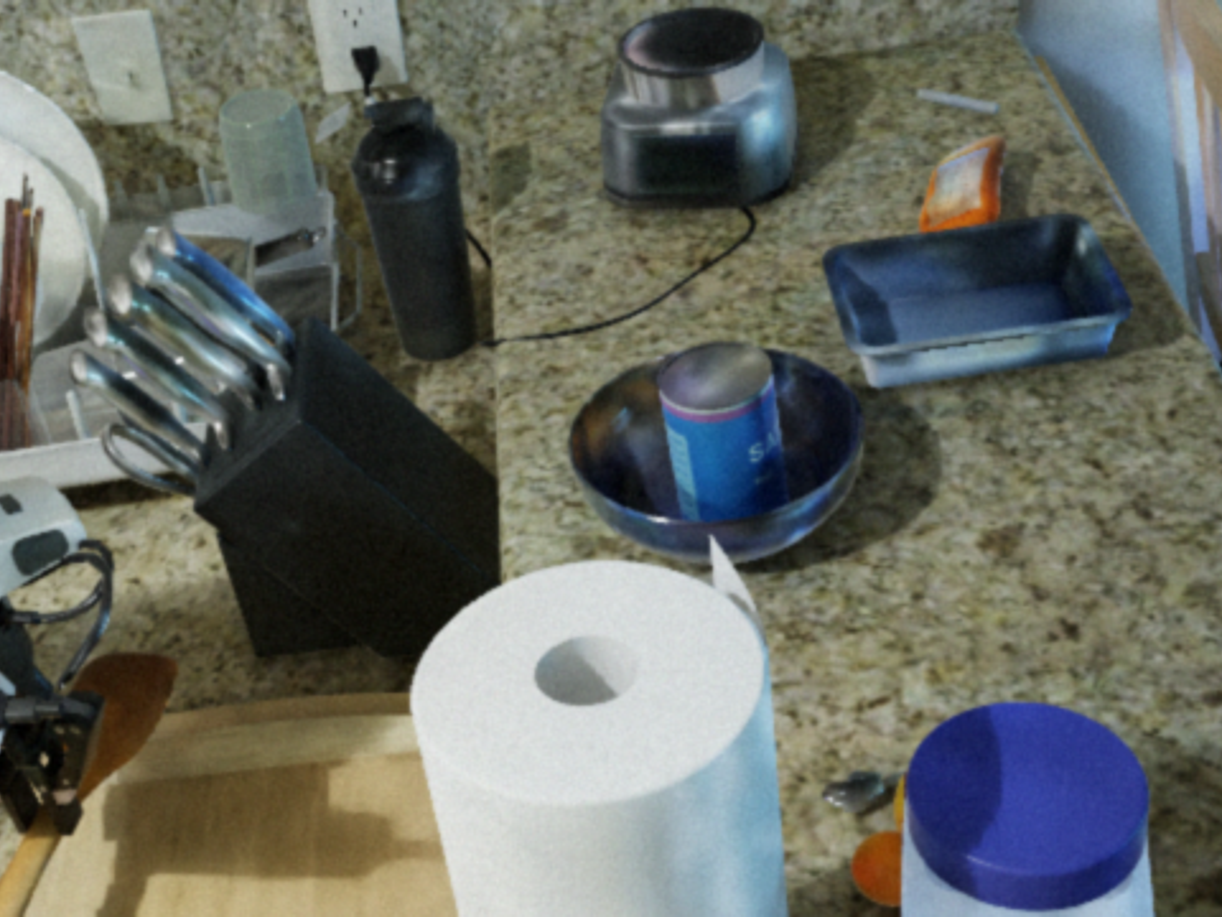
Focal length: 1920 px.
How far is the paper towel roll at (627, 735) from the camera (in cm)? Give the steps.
Actual size ≈ 13.7 cm
Edges: (420, 751), (773, 724)
Size in the image = √((773 − 420)² + (751 − 724)²) = 354 px
Depth = focal length × actual size ÷ size in the image = 1920 × 13.7 ÷ 354 = 74.3 cm
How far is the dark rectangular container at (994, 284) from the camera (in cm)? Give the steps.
Actual size ≈ 19.4 cm
Edges: (837, 320), (1119, 280)
Size in the image = √((1119 − 837)² + (320 − 280)²) = 285 px
Depth = focal length × actual size ÷ size in the image = 1920 × 19.4 ÷ 285 = 130.7 cm
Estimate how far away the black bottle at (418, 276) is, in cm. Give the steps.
Actual size ≈ 7.5 cm
Edges: (384, 283), (470, 267)
Size in the image = √((470 − 384)² + (283 − 267)²) = 87 px
Depth = focal length × actual size ÷ size in the image = 1920 × 7.5 ÷ 87 = 165.5 cm
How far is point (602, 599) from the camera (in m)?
0.797
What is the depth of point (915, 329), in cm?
139.2
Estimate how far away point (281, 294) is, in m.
1.762
